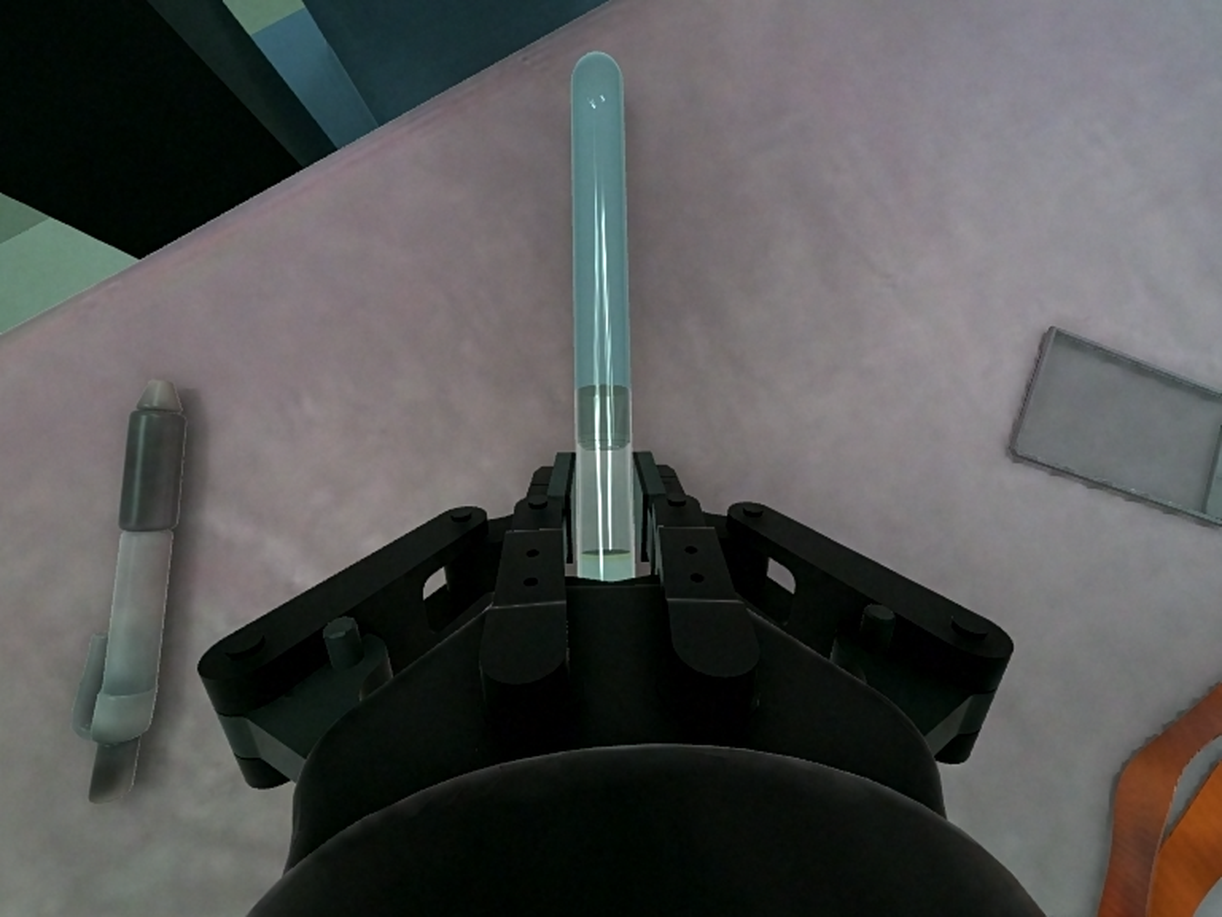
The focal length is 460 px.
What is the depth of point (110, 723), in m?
0.155
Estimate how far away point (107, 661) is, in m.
0.157
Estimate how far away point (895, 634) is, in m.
0.081
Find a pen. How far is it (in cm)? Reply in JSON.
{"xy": [129, 663], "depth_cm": 15.8}
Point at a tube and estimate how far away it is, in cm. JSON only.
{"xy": [592, 164], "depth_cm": 15.7}
